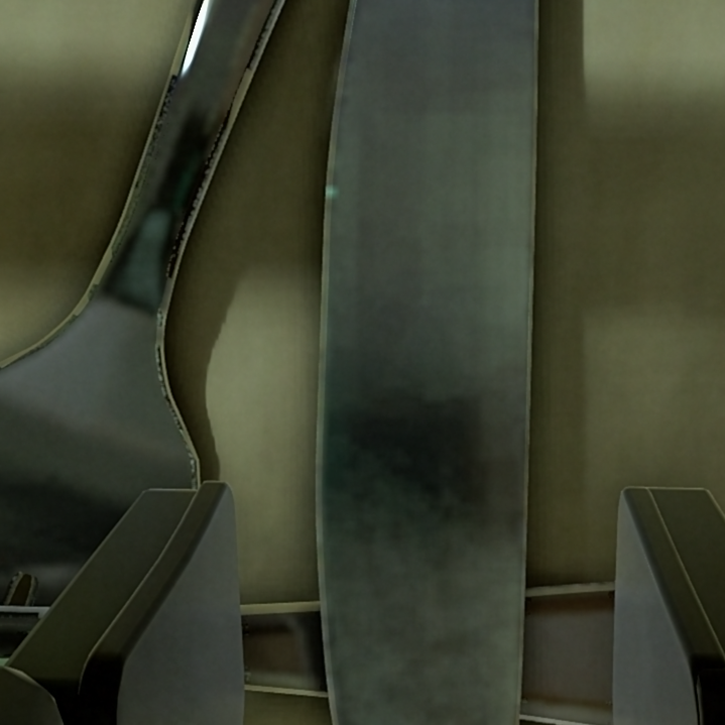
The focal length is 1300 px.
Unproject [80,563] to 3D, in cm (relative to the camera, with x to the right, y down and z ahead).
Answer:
(-3.0, 2.1, 14.0)

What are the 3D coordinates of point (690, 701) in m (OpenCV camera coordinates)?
(0.017, 0.018, 0.068)

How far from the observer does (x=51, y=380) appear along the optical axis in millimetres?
134

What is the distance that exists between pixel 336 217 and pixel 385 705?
0.049 metres

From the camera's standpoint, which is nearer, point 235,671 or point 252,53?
point 235,671

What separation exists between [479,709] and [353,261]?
48 millimetres

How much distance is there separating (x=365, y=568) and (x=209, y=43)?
5.3 centimetres

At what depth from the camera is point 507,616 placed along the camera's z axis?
0.132 m

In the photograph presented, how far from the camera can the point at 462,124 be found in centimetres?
12.6

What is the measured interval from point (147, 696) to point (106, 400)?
0.212ft

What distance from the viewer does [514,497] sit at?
0.131m

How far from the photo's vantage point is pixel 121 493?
0.456 ft

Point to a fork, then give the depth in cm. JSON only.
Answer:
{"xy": [109, 416], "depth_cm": 13.6}

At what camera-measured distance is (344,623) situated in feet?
0.427

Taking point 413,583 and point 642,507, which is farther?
point 413,583

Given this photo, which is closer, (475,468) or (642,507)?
(642,507)

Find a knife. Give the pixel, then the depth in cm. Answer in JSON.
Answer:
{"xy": [445, 568], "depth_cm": 13.1}

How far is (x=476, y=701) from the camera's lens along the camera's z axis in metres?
0.133

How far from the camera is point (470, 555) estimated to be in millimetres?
131
